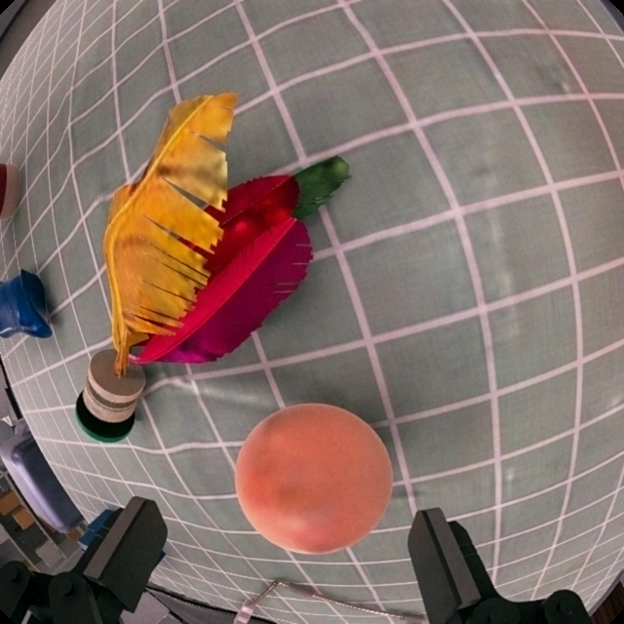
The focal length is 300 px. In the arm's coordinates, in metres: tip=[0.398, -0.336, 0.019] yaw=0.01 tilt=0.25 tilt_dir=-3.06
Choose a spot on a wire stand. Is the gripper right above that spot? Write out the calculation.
Wire stand: at (412, 617)
Spot straight below the gripper: (319, 435)
Gap right in the image ≈ 0.089 m
Gap up in the image ≈ -0.211 m
Image right, in the arm's axes = (cos(yaw), sin(yaw)) = (cos(0.01), sin(0.01)) = (1.000, 0.010)
Image up, in the arm's axes = (-sin(yaw), cos(yaw)) = (-0.010, 1.000)
Move = gap right × image right + gap up × image up = 0.089 × (1.000, 0.010) + (-0.211) × (-0.010, 1.000) = (0.091, -0.210) m
New position = tip + move = (0.398, -0.336) + (0.091, -0.210) = (0.489, -0.546) m
Length of the move = √(0.091² + (-0.210)²) = 0.229 m
Lined up (within 0.02 m)? 0.229 ≥ 0.02, so no
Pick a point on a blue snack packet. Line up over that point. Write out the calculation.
Blue snack packet: at (20, 316)
Spot straight below the gripper: (319, 435)
Gap right in the image ≈ -0.221 m
Gap up in the image ≈ 0.051 m
Image right, in the arm's axes = (cos(yaw), sin(yaw)) = (cos(0.01), sin(0.01)) = (1.000, 0.010)
Image up, in the arm's axes = (-sin(yaw), cos(yaw)) = (-0.010, 1.000)
Move = gap right × image right + gap up × image up = -0.221 × (1.000, 0.010) + 0.051 × (-0.010, 1.000) = (-0.222, 0.049) m
New position = tip + move = (0.398, -0.336) + (-0.222, 0.049) = (0.176, -0.287) m
Length of the move = √((-0.222)² + 0.049²) = 0.227 m
Lined up before the move (within 0.02 m)? 0.227 ≥ 0.02, so no
